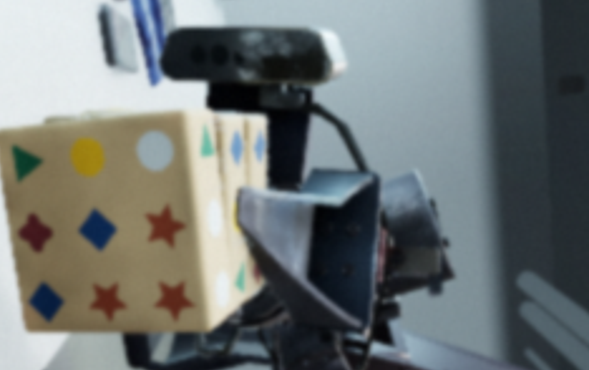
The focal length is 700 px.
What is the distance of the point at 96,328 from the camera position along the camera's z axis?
0.184 meters

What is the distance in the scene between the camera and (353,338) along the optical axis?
15.64 inches

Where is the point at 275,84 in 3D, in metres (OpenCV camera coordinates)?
(-0.008, -0.042, 0.294)

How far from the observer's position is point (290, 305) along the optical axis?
243 millimetres

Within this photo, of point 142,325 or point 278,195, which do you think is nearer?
point 142,325

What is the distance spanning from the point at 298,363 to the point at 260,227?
18.5 centimetres

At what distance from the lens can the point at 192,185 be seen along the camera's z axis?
0.566ft

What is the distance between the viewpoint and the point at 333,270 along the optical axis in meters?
0.258

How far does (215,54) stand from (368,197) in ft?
0.302

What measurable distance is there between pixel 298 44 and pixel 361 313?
0.112m

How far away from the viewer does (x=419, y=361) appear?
421mm

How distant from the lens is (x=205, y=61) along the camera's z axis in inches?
11.74

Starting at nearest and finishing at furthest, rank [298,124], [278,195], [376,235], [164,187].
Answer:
[164,187] < [278,195] < [376,235] < [298,124]

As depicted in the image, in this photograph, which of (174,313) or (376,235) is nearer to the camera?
(174,313)

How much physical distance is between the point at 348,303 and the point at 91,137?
0.119 m

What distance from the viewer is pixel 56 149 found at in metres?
0.180

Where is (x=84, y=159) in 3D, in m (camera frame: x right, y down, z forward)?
(-0.054, -0.006, 0.178)
